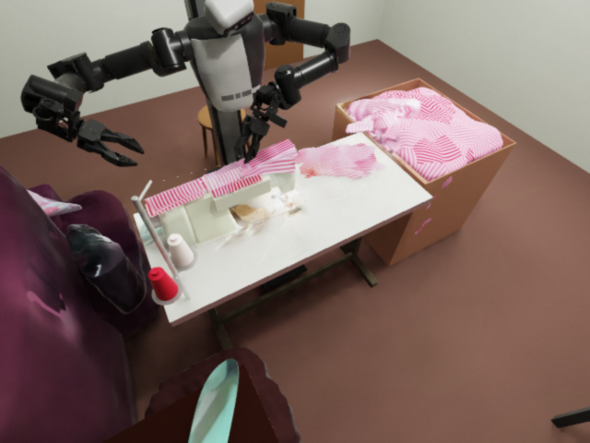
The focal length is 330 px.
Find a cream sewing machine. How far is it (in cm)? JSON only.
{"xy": [214, 213], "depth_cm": 130.1}
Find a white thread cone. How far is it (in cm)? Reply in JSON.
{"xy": [177, 243], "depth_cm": 101.7}
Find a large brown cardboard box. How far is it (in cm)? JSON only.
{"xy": [461, 203], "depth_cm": 199.7}
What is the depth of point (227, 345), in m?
1.80
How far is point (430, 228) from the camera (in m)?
2.03
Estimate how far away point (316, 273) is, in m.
2.03
